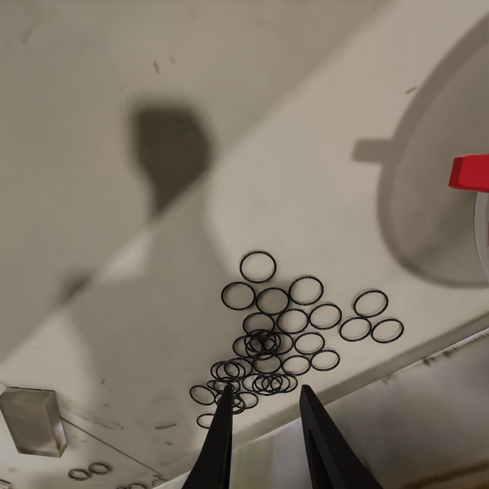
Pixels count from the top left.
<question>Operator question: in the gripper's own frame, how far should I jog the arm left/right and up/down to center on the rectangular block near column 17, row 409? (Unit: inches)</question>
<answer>left by 6.4 inches, then down by 2.3 inches</answer>
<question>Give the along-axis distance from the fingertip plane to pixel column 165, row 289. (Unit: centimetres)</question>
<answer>3.5 centimetres</answer>
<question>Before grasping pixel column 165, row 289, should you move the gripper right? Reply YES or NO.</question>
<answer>NO</answer>
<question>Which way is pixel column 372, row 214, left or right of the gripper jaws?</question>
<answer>right</answer>
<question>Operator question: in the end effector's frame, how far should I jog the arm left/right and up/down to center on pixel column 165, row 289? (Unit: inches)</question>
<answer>left by 2.1 inches, then up by 1.3 inches</answer>
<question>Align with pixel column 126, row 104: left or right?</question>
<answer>left</answer>
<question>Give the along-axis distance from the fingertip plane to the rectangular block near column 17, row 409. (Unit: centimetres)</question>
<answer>2.4 centimetres</answer>
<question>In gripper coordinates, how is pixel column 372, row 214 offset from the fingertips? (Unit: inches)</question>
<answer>right by 2.0 inches, then up by 3.0 inches, then forward by 1.4 inches</answer>
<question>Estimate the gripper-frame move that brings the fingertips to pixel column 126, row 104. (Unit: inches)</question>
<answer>left by 2.2 inches, then up by 4.7 inches, then forward by 1.4 inches</answer>
